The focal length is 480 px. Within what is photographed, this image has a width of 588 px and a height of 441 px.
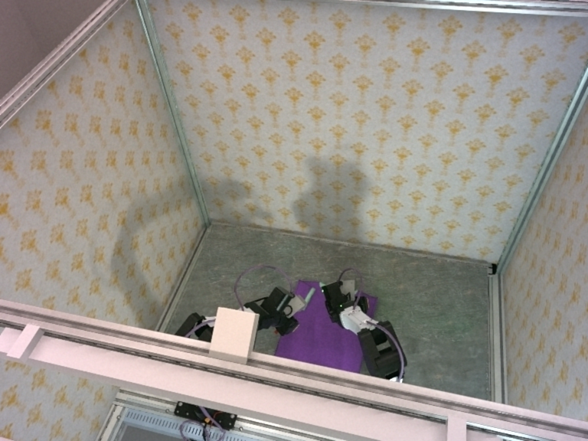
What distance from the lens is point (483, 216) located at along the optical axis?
1.702m

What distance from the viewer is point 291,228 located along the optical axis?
202.0 centimetres

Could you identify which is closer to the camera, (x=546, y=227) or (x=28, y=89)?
(x=28, y=89)

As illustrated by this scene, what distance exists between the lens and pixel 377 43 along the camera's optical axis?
1.316 metres

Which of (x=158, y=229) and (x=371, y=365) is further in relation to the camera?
(x=158, y=229)

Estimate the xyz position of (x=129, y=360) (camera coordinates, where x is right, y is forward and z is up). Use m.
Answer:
(-0.216, 0.634, -0.185)

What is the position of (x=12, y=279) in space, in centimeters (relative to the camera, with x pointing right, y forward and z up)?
(-62.8, 107.6, -13.2)

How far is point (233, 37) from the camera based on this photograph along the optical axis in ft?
4.620

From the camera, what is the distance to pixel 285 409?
582 millimetres

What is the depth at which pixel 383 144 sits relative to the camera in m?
1.570

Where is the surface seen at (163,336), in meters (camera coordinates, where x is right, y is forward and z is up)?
(-0.173, 0.638, -0.154)

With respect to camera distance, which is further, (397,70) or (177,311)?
(177,311)

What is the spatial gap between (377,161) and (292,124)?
314 mm

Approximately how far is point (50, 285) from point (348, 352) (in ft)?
3.106

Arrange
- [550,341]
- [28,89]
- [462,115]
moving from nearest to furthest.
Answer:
[28,89] → [550,341] → [462,115]

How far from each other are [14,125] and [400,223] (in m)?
1.305

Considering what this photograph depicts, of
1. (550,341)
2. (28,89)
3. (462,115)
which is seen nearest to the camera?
(28,89)

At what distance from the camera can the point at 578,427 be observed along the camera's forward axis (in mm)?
535

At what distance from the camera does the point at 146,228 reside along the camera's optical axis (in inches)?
64.17

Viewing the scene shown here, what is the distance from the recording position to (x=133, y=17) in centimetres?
137.9

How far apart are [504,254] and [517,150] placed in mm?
473

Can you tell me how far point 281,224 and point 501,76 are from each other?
1.026 metres

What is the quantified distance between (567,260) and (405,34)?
2.357 feet
